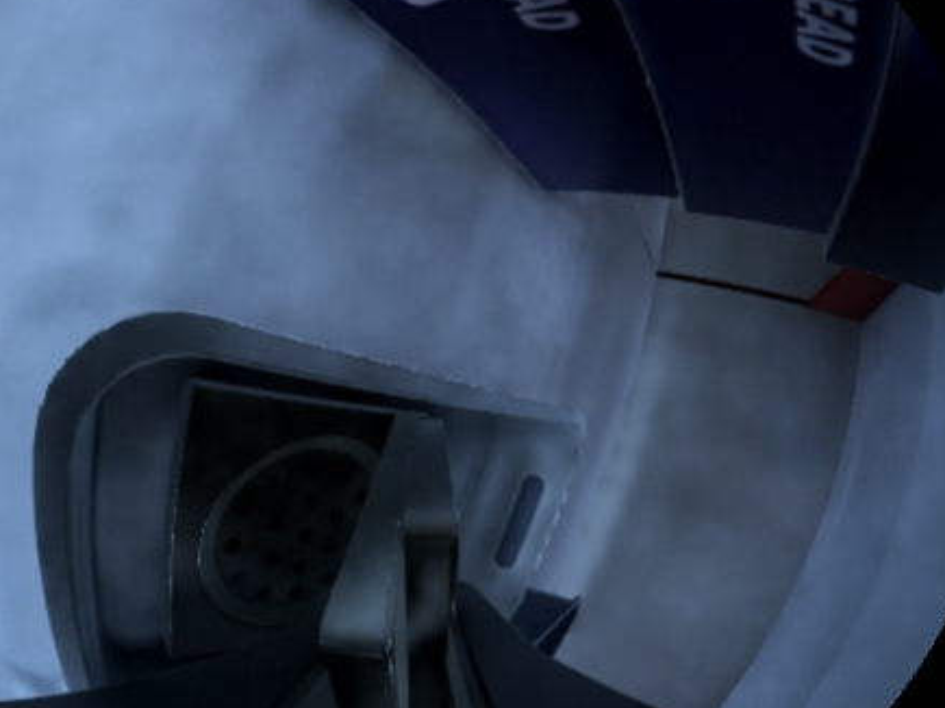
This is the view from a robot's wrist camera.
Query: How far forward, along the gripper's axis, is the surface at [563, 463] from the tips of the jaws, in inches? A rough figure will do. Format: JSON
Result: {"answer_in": 4}
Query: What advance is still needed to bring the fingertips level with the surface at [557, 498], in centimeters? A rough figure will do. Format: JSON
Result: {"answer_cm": 11}
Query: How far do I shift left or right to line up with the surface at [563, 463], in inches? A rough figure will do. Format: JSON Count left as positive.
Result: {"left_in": -3}
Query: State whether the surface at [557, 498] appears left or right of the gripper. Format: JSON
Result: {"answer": "right"}
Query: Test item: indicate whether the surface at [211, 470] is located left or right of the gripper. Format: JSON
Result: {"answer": "left"}
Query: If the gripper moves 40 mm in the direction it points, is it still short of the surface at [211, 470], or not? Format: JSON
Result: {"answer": false}
